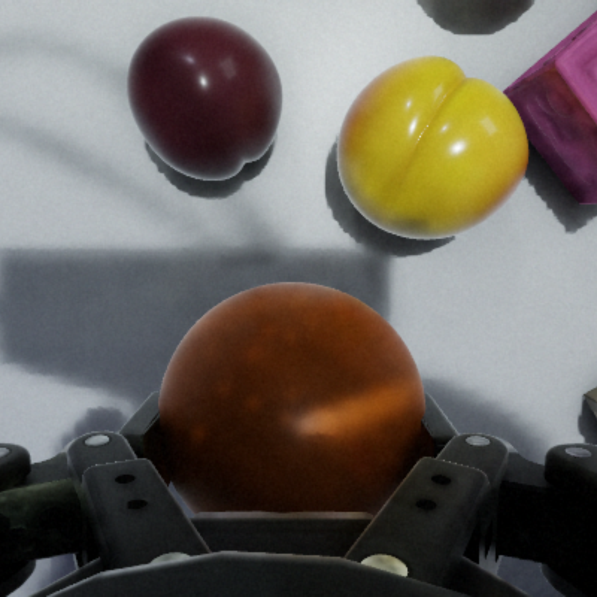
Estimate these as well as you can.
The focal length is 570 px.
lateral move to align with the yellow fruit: 4.6 cm right.
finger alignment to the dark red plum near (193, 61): 2.9 cm left, 10.7 cm up.
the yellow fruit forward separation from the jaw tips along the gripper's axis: 0.5 cm.
